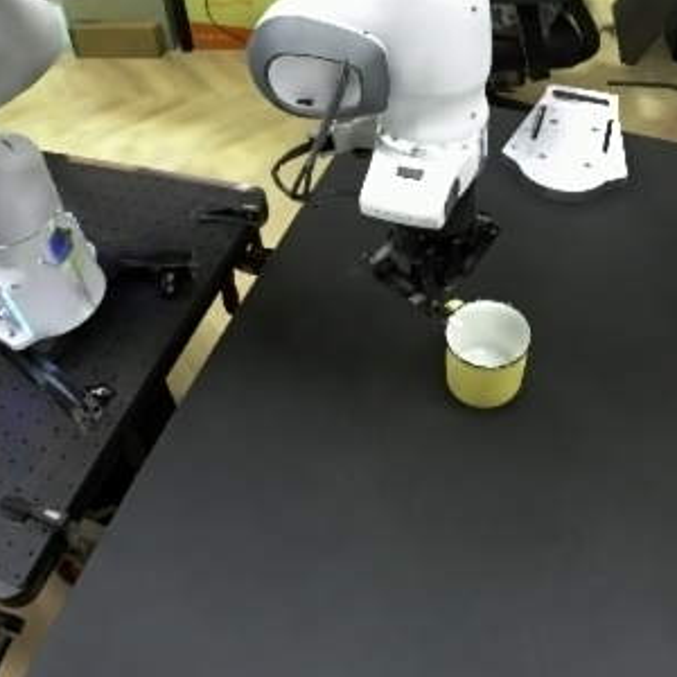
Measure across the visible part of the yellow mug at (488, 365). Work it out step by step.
Physical size ≈ 11.9 cm
Opposite edges: (488, 300), (488, 407)
Size in pixels = 407 - 300 = 107 px
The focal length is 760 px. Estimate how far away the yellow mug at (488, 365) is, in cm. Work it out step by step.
Depth = focal length × physical size / size in pixels = 760 × 11.9 / 107 = 84.5 cm
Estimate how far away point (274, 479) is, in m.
0.782
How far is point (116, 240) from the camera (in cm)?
105.4
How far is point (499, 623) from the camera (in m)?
0.658
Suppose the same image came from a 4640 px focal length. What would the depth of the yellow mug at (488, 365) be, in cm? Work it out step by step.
Depth = focal length × physical size / size in pixels = 4640 × 11.9 / 107 = 516.0 cm
